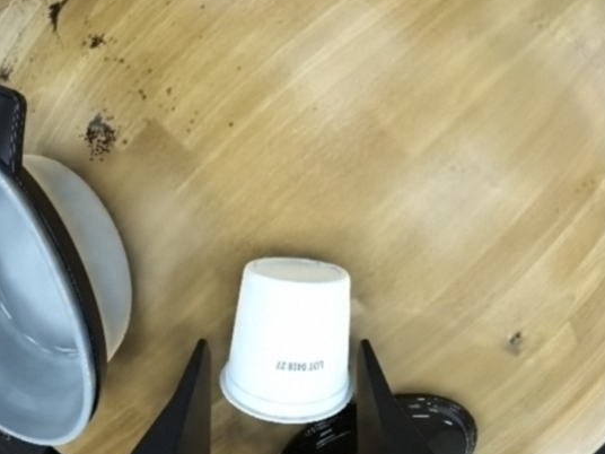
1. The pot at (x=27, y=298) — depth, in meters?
The depth is 0.127 m.
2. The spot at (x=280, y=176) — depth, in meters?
The depth is 0.121 m.
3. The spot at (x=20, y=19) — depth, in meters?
The depth is 0.098 m.
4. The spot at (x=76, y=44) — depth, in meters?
The depth is 0.105 m.
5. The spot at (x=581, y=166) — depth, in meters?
The depth is 0.123 m.
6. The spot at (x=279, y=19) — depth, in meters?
The depth is 0.108 m.
